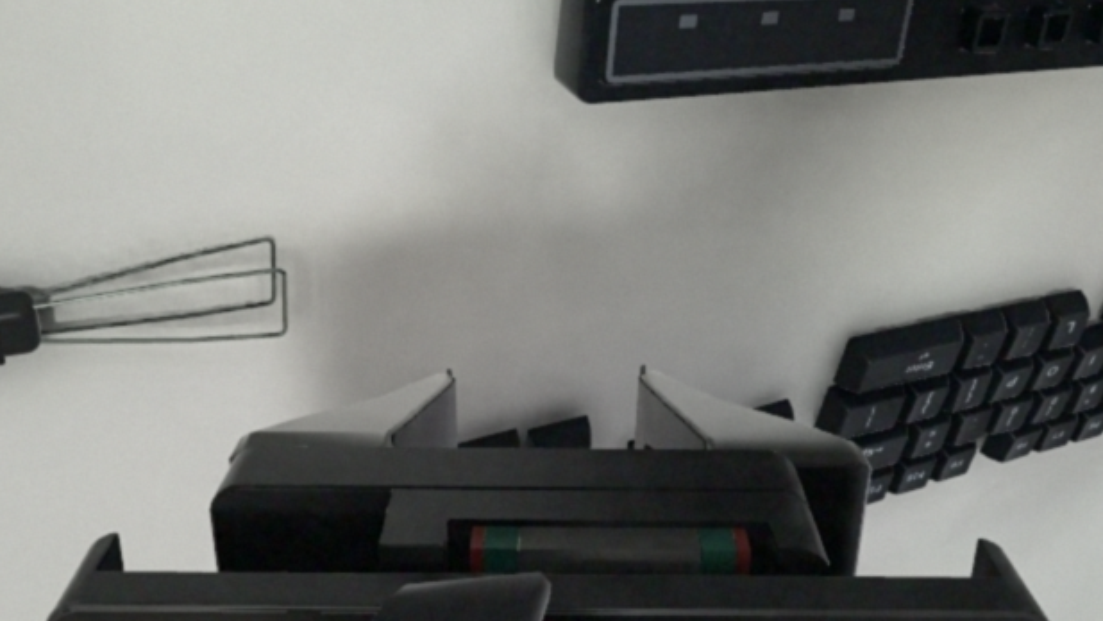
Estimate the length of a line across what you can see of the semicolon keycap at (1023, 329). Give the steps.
Real span: about 1.8 cm
Edges: (1023, 302), (1023, 355)
Span in the image = 355 - 302 = 53 px
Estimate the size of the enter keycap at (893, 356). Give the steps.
Real span: about 4.1 cm
Edges: (836, 369), (963, 341)
Span in the image = sqrt((963 - 836)^2 + (369 - 341)^2) = 130 px
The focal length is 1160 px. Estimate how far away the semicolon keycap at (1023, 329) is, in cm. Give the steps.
Distance from the camera = focal length * real span / span in the image = 1160 * 1.8 / 53 = 39.4 cm
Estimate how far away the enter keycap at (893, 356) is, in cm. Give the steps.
Distance from the camera = focal length * real span / span in the image = 1160 * 4.1 / 130 = 36.6 cm
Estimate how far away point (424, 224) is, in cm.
26.0
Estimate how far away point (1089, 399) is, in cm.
41.5
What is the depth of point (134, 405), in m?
0.26
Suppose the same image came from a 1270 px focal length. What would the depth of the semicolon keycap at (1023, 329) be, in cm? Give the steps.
Distance from the camera = focal length * real span / span in the image = 1270 * 1.8 / 53 = 43.1 cm
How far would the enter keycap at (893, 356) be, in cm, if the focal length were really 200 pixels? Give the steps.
Distance from the camera = focal length * real span / span in the image = 200 * 4.1 / 130 = 6.3 cm
